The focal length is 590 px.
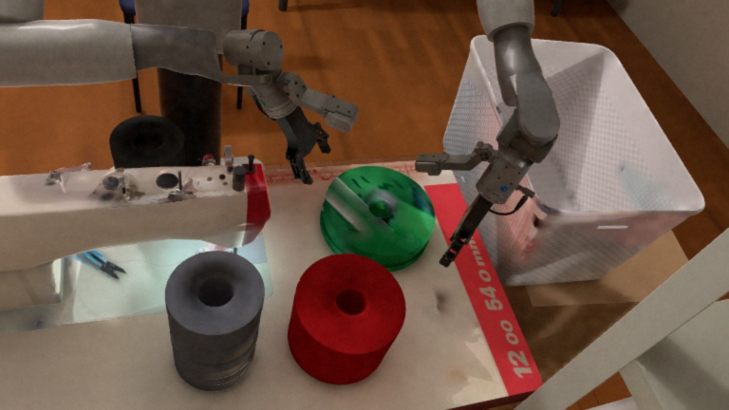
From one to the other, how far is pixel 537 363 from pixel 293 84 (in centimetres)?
100.5

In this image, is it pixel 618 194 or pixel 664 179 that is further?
pixel 618 194

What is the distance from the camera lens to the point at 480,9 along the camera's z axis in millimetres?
940

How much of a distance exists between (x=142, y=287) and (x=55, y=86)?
1619 mm

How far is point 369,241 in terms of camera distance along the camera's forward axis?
1.05 m

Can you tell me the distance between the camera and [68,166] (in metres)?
2.03

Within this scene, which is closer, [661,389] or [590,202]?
[661,389]

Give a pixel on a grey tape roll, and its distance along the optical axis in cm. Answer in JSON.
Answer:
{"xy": [209, 295], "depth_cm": 82.5}

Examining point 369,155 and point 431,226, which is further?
point 369,155

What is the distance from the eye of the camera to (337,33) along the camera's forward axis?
2.81m

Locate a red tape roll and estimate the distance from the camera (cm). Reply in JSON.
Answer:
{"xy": [364, 321], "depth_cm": 87.4}

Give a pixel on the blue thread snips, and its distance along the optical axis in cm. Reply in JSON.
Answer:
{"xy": [107, 265], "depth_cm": 97.7}

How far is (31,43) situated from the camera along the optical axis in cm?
76.2

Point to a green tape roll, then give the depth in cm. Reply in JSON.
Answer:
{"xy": [352, 199], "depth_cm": 110.3}

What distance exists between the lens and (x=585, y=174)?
54.96 inches

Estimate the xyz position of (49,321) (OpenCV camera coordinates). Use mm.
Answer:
(-486, 179, 904)

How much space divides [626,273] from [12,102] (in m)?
2.13

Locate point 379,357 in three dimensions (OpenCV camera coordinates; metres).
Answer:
(0.022, 0.232, 0.891)

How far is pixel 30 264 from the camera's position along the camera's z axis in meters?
0.81

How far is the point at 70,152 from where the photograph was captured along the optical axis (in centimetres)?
206.7

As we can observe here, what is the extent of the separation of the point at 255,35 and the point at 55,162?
147.2 cm
